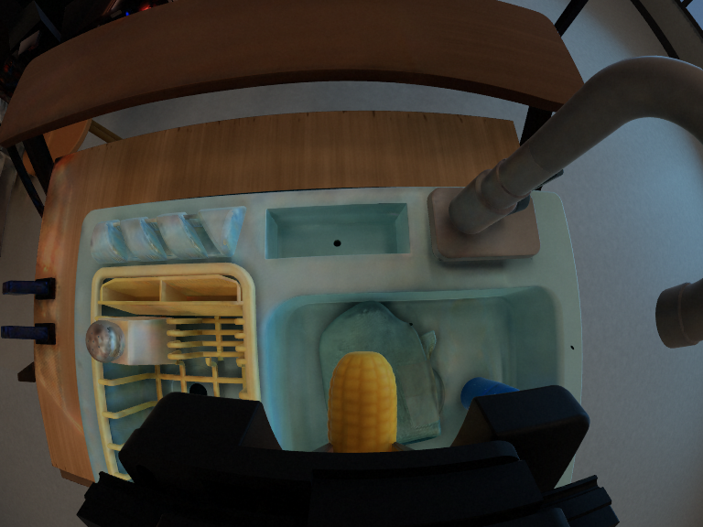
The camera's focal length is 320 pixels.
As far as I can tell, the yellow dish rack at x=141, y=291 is 8 inches from the camera.
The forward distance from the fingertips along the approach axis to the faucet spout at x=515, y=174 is 1 inch.
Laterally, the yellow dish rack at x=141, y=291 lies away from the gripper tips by 6 inches left.
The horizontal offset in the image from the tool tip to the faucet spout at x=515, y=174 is 3 inches right.
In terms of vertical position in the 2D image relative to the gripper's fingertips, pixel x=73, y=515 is further down.
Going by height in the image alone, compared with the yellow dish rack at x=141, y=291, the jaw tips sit lower.
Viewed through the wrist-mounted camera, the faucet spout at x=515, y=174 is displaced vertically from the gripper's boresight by 5 inches up.
